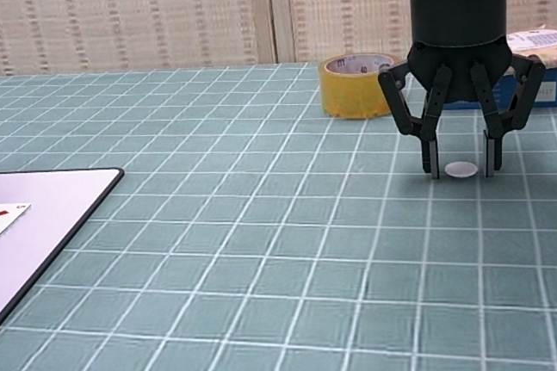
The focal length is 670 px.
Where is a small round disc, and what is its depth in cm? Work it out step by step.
Pixel: (461, 169)
Edge pixels: (444, 169), (477, 169)
Apparent span = 477 - 444 = 33 px
Physical span ~ 2.8 cm
Depth = focal length * physical span / apparent span = 670 * 2.8 / 33 = 56.8 cm
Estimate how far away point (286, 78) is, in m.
0.908
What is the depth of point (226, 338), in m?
0.416
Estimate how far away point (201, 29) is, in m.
1.008
